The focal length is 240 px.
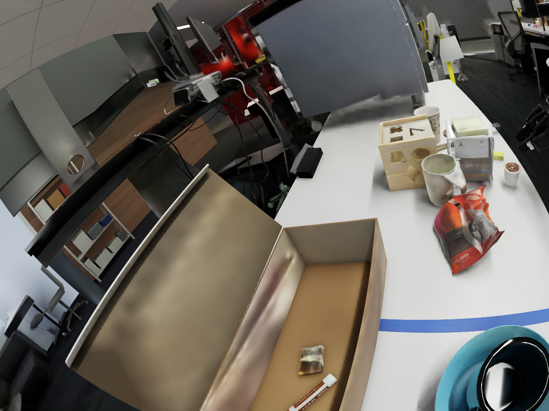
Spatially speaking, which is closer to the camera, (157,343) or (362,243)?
(157,343)

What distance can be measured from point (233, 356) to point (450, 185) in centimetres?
53.1

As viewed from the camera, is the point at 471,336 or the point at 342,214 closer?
the point at 471,336

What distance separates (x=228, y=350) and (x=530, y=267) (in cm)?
54.5

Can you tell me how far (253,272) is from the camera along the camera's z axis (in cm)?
41.0

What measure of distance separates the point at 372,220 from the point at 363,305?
0.518ft

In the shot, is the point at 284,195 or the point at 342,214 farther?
the point at 284,195

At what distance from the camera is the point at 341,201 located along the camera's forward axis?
66.6cm

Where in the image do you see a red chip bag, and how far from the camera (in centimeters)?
[466, 217], 33.2 centimeters

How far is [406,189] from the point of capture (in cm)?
56.6

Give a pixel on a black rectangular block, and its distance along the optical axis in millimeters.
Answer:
(312,158), 901 millimeters

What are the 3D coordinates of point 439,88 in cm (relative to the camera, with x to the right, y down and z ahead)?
(85.3, -60.5, 93.2)

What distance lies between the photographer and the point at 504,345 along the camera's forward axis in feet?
0.488

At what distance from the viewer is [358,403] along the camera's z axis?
0.241m

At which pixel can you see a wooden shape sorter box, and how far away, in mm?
[409, 157], 504 mm

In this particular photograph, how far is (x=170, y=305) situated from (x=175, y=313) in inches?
0.55

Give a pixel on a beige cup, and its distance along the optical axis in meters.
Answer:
(437,178), 0.414 meters

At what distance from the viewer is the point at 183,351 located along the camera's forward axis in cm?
28.3

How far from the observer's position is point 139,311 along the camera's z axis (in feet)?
0.894

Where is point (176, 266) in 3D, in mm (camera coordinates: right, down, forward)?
(-148, 92, 334)

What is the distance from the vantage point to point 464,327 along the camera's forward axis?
26.2 cm
